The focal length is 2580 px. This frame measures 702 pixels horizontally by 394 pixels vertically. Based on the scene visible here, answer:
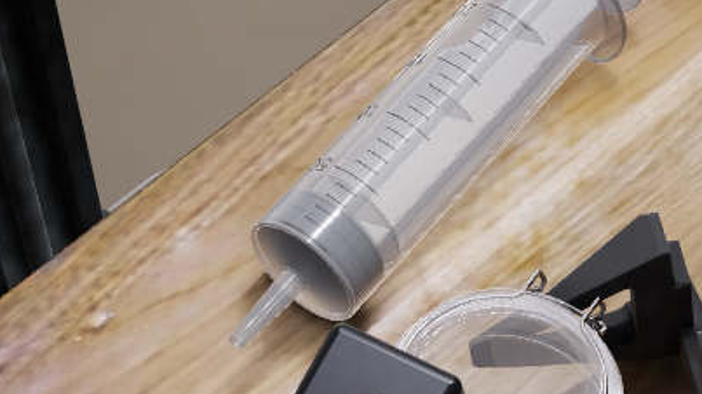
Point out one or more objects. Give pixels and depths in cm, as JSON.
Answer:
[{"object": "clear syringe", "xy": [411, 121], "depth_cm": 94.7}]

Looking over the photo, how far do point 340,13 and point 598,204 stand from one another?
46.92 inches

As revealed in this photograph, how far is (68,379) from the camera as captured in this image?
948mm

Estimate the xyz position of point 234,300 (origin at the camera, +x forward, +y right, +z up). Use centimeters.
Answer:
(96.4, -4.4, -3.9)

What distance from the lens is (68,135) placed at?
1.374 meters

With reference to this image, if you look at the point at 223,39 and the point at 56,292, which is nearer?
the point at 56,292

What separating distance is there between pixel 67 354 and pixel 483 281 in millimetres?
157

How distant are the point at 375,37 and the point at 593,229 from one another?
12.6 centimetres

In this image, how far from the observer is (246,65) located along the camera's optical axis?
2.131m

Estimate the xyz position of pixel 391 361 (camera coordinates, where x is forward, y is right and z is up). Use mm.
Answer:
(715, 11, -46)

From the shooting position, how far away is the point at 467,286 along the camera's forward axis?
96.3cm

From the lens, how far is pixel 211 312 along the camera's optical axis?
3.155 ft

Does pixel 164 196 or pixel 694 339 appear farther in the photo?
pixel 164 196

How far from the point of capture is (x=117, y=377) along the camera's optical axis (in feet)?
3.108

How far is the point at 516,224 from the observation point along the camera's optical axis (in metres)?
0.978

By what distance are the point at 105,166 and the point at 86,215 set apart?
0.647 m

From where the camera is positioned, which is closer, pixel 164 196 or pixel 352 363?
pixel 352 363

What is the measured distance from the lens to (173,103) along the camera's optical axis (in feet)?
6.929
